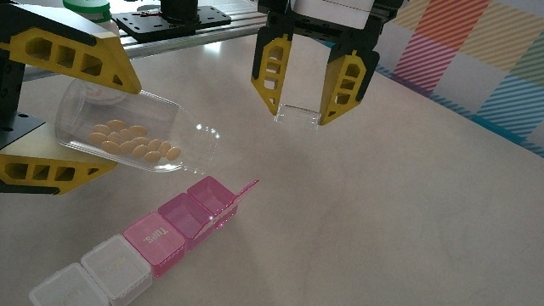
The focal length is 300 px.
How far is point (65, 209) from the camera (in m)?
0.238
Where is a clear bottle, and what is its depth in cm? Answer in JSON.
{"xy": [124, 118], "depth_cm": 17.5}
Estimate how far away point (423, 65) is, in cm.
58.6
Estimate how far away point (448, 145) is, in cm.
42.9
